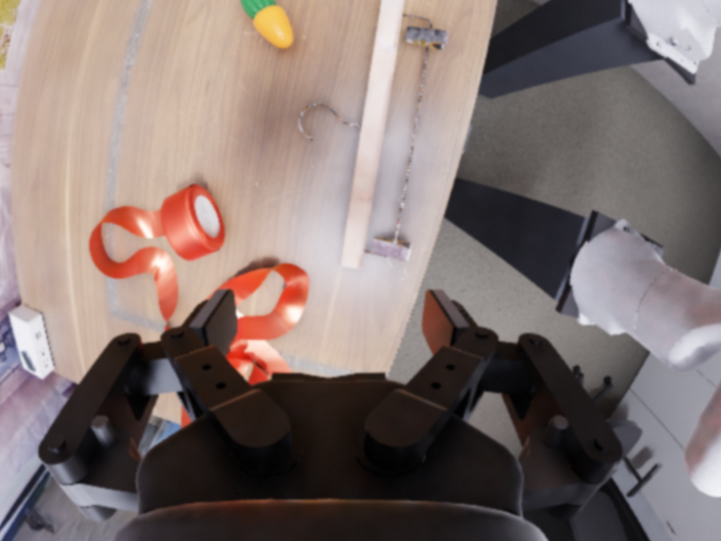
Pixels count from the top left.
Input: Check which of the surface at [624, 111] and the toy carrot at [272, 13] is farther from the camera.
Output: the surface at [624, 111]
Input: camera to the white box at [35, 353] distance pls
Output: 16.4 inches
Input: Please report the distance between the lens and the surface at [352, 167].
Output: 15.6 inches
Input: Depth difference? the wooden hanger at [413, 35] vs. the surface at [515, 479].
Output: 10.8 inches
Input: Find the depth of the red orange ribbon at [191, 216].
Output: 12.8 inches
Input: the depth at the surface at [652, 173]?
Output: 49.7 inches
